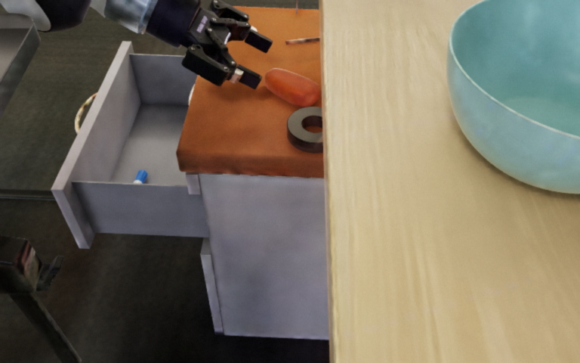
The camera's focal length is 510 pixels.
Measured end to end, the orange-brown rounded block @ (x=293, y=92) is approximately 8.7 centimeters.
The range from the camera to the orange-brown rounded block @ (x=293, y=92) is 72.4 centimeters.
